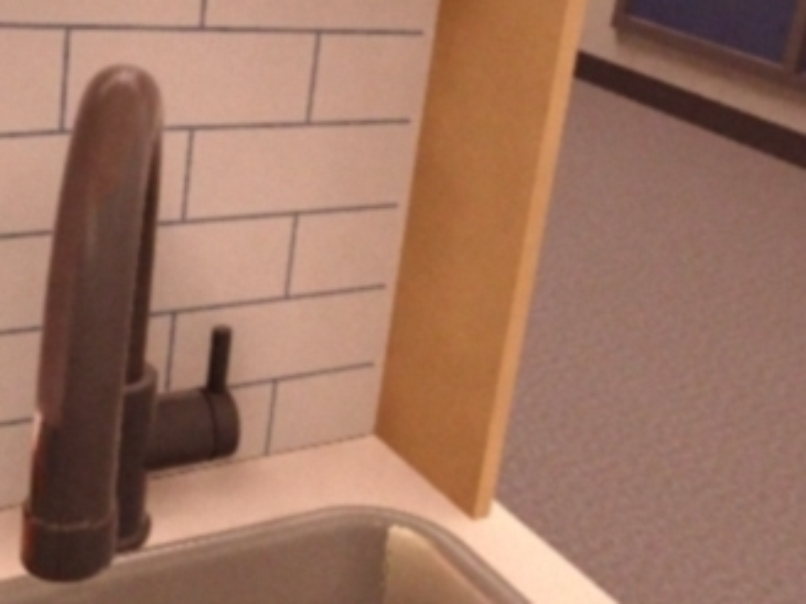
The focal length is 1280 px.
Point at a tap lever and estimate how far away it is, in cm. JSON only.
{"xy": [232, 421], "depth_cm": 48.1}
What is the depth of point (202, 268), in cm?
49.8
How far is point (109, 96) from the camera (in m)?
0.346
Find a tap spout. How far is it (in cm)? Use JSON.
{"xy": [89, 325], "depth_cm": 31.7}
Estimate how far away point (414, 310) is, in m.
0.549
